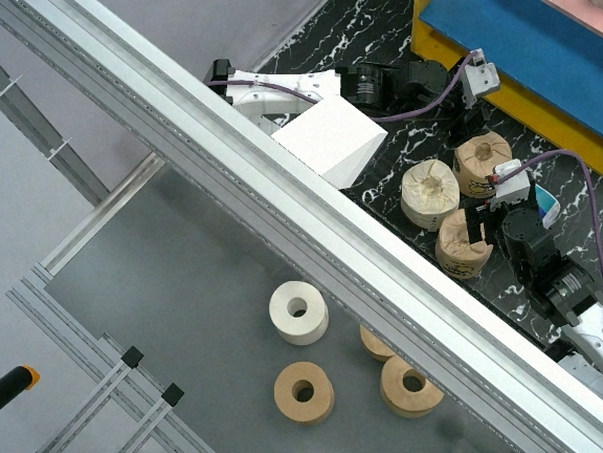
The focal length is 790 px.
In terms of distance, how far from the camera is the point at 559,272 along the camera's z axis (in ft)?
3.66

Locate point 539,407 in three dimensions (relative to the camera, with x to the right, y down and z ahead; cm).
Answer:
(15.6, 11.8, 51.4)

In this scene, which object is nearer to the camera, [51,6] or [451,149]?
[51,6]

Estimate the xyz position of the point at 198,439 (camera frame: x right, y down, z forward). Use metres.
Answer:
(-0.195, 0.403, 1.508)

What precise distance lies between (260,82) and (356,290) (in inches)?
27.35

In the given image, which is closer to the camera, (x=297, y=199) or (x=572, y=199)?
(x=297, y=199)

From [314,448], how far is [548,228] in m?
0.61

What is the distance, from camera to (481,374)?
20.66 inches

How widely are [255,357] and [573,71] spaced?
0.83 m

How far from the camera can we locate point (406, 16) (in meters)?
1.76

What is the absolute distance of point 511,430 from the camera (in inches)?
21.61

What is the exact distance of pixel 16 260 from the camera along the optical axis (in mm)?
2475

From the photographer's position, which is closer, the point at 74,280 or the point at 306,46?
the point at 74,280

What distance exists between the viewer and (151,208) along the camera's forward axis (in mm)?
1666

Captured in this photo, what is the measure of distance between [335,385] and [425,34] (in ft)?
2.52

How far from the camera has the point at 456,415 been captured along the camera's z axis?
1477 mm

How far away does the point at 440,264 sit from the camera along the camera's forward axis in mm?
1564
